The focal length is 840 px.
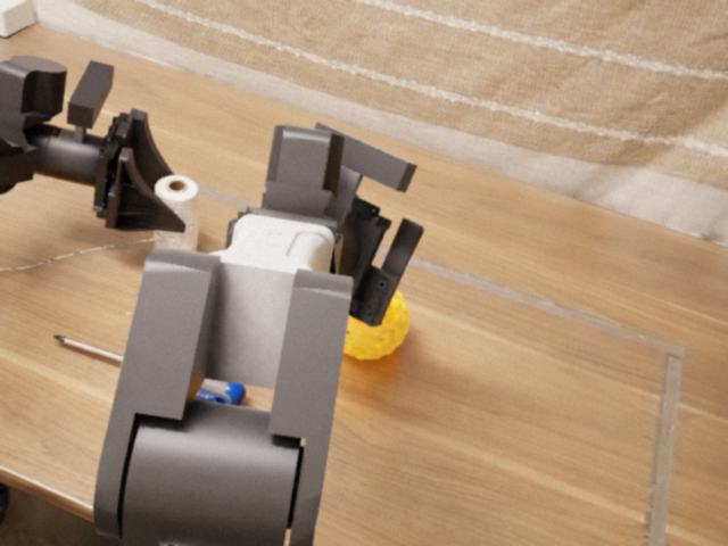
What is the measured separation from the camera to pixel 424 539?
2.527 ft

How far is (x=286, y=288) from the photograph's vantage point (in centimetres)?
38.2

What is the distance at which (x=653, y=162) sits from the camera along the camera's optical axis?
3.830ft

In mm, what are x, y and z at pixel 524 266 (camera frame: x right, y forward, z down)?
(211, 1094, -8)

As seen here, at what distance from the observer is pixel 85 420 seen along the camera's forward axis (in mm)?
816

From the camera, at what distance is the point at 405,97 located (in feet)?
4.047

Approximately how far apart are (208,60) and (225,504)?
1.089m

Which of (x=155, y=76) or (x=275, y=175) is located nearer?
(x=275, y=175)

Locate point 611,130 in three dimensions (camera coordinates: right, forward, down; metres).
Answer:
(0.342, 1.156, -0.197)

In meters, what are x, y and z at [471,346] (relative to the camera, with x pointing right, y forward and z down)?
(0.125, 0.969, 0.085)

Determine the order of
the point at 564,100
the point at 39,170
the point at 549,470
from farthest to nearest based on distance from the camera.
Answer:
the point at 564,100, the point at 39,170, the point at 549,470

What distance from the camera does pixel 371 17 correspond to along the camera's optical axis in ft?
3.860

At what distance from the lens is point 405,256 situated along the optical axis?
0.744 m

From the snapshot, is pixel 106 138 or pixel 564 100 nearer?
pixel 106 138

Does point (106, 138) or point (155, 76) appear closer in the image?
point (106, 138)

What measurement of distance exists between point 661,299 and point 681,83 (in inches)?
11.09

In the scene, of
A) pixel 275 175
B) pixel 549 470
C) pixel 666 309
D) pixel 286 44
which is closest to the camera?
pixel 275 175

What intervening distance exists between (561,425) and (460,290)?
0.222 metres

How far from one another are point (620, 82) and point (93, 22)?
82.7cm

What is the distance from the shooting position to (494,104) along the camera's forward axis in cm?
119.0

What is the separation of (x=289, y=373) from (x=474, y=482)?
525 mm

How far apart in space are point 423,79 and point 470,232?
24.3 cm

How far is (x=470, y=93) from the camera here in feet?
3.916
